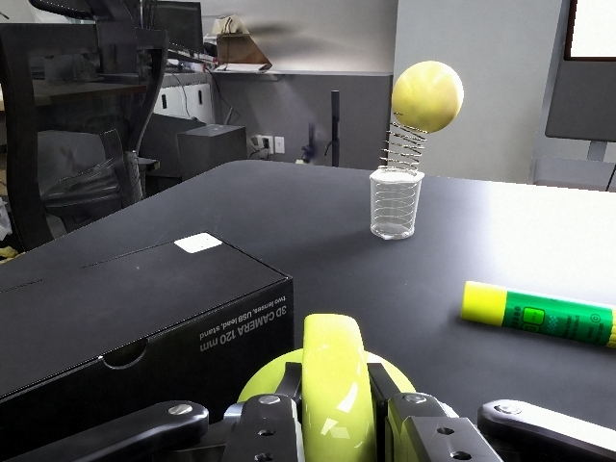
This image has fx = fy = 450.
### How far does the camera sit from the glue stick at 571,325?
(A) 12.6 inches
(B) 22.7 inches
(A)

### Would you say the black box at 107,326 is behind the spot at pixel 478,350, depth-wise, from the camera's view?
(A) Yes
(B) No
(B)

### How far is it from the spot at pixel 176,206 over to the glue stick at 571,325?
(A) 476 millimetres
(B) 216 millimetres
(A)

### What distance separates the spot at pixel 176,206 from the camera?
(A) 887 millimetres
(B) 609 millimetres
(B)

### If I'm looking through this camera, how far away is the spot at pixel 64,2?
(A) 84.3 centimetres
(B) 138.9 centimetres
(A)

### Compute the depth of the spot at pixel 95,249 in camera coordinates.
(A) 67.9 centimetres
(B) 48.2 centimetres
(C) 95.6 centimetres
(B)

